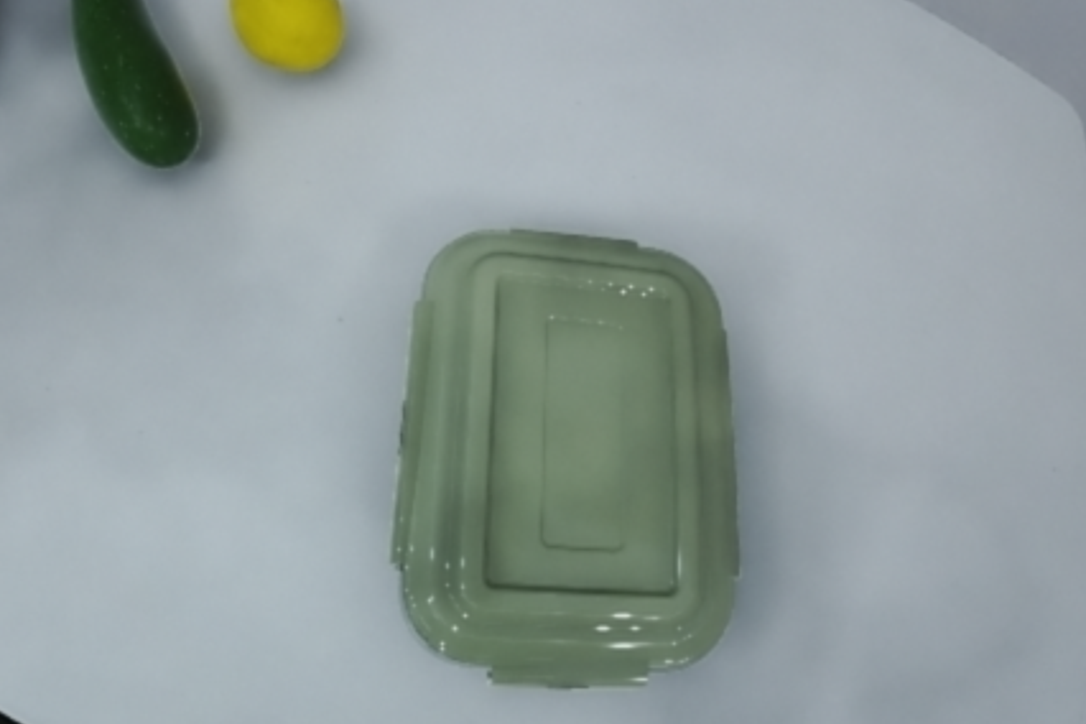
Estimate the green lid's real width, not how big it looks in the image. Approximately 10.6 cm
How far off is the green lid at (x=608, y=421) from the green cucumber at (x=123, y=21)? Approximately 26.9 cm
